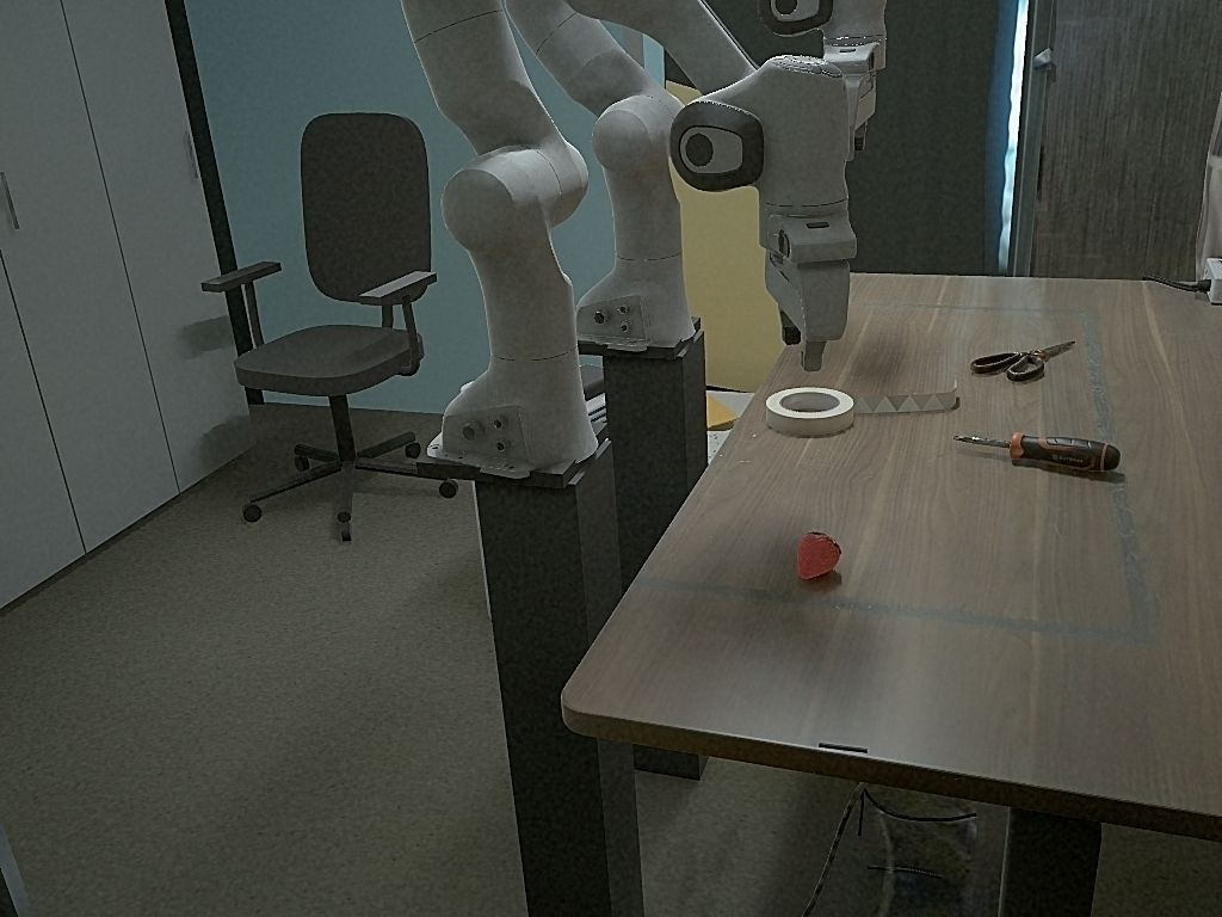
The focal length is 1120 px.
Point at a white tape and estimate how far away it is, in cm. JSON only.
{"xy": [841, 407], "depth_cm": 149.7}
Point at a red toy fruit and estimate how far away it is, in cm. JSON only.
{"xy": [825, 551], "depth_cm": 112.4}
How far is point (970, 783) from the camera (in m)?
0.86
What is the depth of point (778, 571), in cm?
115.7
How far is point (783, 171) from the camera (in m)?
1.07
